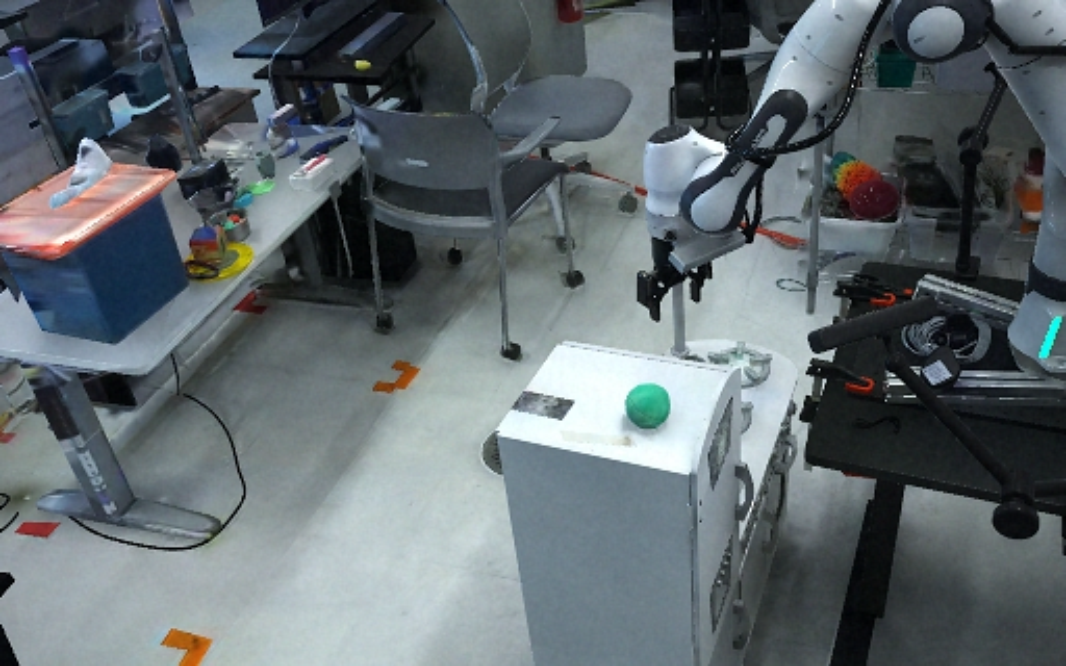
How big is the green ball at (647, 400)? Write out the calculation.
Physical span ~ 6.5 cm
Endpoints: (647, 382), (647, 428)
Span in the image = 428 - 382 = 46 px
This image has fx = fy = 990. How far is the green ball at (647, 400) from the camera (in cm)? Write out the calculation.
Distance from the camera = focal length * physical span / span in the image = 990 * 6.5 / 46 = 139.9 cm
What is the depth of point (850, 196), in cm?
295.3
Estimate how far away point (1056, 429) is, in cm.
152.9
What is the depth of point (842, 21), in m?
1.349
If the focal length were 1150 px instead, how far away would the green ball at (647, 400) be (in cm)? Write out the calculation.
Distance from the camera = focal length * physical span / span in the image = 1150 * 6.5 / 46 = 162.5 cm
